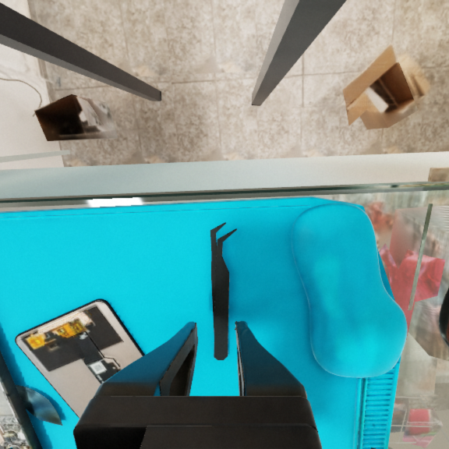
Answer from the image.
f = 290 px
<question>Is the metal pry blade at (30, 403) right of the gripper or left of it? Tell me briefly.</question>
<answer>Left!</answer>
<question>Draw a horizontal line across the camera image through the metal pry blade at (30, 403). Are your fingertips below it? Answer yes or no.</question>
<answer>No.</answer>
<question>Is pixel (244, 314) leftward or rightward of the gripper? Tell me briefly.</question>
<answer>Right, I think.</answer>
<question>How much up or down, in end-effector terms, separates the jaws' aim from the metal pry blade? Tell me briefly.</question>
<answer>Nudge it 79 mm down.</answer>
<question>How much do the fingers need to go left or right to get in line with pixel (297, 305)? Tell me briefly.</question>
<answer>It comes to 50 mm to the right.</answer>
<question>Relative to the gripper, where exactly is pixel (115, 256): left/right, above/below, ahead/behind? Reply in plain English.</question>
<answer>About 63 mm to the left, 36 mm up and 22 mm forward.</answer>
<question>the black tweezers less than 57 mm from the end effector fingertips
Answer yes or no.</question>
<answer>yes</answer>
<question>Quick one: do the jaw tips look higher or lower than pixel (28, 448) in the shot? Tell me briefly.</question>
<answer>In the shot, the jaw tips appear higher than pixel (28, 448).</answer>
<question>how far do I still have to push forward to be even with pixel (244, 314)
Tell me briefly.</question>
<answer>About 22 mm.</answer>
